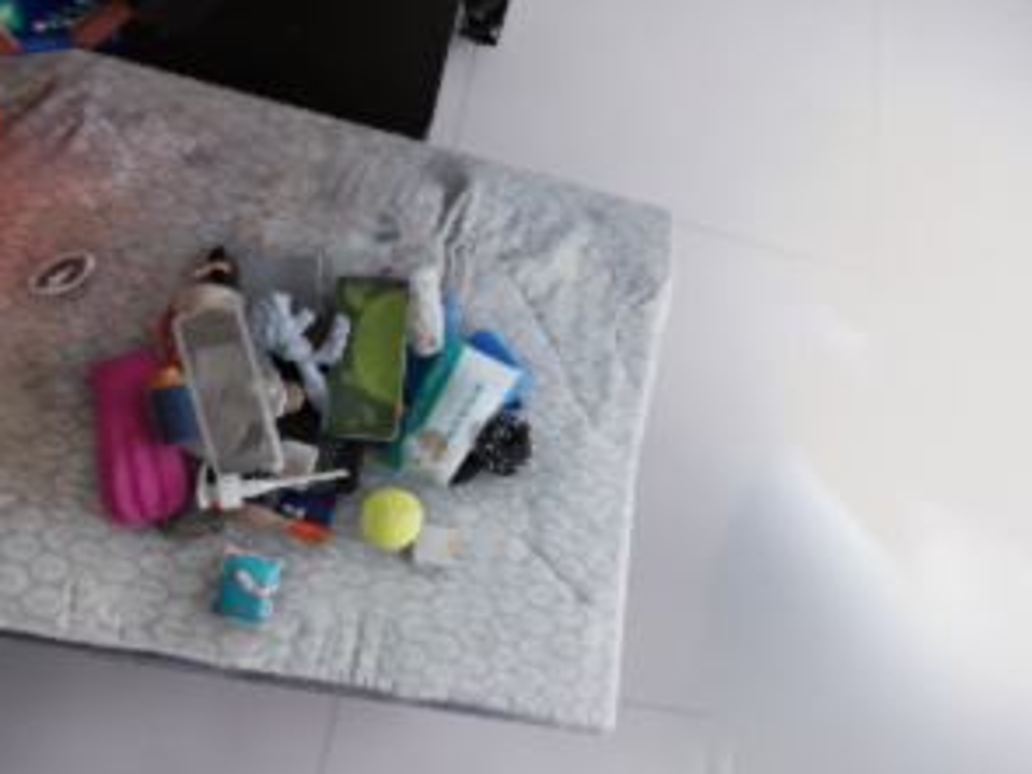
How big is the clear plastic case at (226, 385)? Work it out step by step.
Physical size: about 15.4 cm
Edge pixels: (203, 304), (251, 472)
Size in the image = sqrt((251 - 203)^2 + (472 - 304)^2) = 175 px
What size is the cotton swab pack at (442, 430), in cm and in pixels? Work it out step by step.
Physical size: about 12.9 cm
Edge pixels: (420, 476), (481, 353)
Size in the image = sqrt((481 - 420)^2 + (476 - 353)^2) = 137 px
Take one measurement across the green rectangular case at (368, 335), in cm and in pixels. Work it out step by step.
Physical size: about 15.0 cm
Edge pixels: (359, 437), (374, 277)
Size in the image = sqrt((374 - 359)^2 + (437 - 277)^2) = 161 px
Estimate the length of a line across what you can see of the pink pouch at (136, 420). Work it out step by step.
Physical size: about 15.0 cm
Edge pixels: (131, 354), (145, 521)
Size in the image = sqrt((145 - 131)^2 + (521 - 354)^2) = 168 px
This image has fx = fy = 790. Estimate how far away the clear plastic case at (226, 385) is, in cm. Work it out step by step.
Depth = focal length * physical size / size in the image = 790 * 15.4 / 175 = 69.5 cm
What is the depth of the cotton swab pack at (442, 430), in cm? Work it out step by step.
Depth = focal length * physical size / size in the image = 790 * 12.9 / 137 = 74.4 cm
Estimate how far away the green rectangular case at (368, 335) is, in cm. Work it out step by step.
Depth = focal length * physical size / size in the image = 790 * 15.0 / 161 = 73.6 cm
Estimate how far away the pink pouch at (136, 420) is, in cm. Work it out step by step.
Depth = focal length * physical size / size in the image = 790 * 15.0 / 168 = 70.5 cm
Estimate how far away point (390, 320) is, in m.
0.736
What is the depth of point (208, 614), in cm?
66.9
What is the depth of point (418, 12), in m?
1.024
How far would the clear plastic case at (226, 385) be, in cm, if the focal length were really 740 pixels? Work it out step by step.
Depth = focal length * physical size / size in the image = 740 * 15.4 / 175 = 65.1 cm
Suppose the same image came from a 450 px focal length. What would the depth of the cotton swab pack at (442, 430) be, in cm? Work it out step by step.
Depth = focal length * physical size / size in the image = 450 * 12.9 / 137 = 42.4 cm
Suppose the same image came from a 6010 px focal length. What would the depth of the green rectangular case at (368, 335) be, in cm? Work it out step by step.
Depth = focal length * physical size / size in the image = 6010 * 15.0 / 161 = 559.9 cm
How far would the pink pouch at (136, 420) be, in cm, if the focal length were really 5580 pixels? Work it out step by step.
Depth = focal length * physical size / size in the image = 5580 * 15.0 / 168 = 498.2 cm
